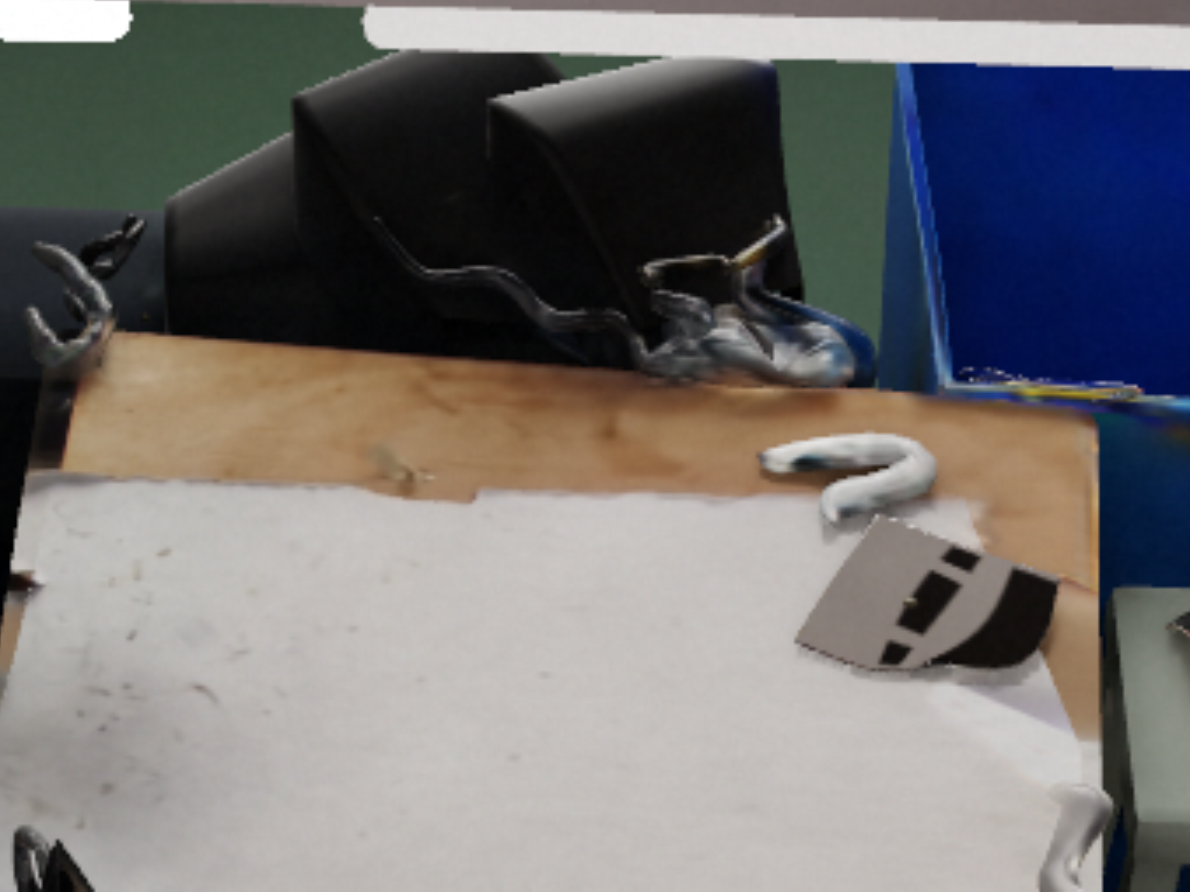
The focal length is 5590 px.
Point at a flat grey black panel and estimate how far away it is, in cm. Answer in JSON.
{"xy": [932, 599], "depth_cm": 413.9}
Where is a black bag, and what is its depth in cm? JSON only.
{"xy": [635, 229], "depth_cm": 438.8}
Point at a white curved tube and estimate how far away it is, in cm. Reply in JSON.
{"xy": [848, 449], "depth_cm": 425.8}
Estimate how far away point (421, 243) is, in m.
4.415
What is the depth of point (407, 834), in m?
3.969
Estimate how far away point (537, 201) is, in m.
4.405
